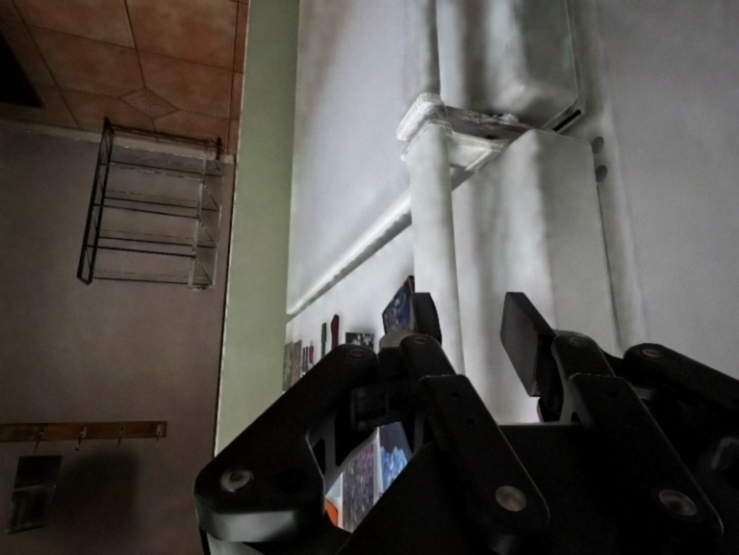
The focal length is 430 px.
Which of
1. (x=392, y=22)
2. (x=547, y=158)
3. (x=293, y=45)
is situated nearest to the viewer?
(x=547, y=158)

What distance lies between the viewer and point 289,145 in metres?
1.103

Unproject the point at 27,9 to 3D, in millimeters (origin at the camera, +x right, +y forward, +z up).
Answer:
(-1150, 1459, 901)

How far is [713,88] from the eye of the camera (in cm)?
27.0

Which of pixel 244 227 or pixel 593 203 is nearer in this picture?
pixel 593 203

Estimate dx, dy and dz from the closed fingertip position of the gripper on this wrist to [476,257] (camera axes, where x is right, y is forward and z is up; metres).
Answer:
(0.021, 0.068, 0.025)

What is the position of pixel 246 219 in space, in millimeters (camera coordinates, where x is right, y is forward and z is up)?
(-290, 1026, 138)

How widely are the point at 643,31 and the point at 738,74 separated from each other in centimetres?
8.3

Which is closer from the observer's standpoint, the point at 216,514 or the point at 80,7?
the point at 216,514

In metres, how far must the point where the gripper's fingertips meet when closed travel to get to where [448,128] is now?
0.094

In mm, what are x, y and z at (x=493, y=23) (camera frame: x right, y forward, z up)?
(67, 234, 137)

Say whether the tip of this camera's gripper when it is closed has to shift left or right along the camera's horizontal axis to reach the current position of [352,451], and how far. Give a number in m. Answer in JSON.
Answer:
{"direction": "left", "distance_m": 0.042}

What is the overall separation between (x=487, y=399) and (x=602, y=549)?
0.154 metres

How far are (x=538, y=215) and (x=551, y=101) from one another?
6.8 cm

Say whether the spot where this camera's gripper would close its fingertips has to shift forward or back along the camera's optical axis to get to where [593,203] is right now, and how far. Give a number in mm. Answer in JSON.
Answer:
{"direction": "forward", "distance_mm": 36}

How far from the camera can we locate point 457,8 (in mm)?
275

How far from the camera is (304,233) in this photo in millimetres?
759

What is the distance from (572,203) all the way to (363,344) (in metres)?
0.242

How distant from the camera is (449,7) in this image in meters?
0.285

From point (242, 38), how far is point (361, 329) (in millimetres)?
1548

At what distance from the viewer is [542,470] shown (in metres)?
0.082

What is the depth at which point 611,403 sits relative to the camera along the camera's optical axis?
9.0 cm

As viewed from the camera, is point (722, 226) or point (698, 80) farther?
point (698, 80)

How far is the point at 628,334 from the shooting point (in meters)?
0.209

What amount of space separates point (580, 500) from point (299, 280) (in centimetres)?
71.3

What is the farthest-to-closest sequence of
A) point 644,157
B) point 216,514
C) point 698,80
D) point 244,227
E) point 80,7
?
point 80,7, point 244,227, point 698,80, point 644,157, point 216,514

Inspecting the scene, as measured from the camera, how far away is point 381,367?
12.1cm
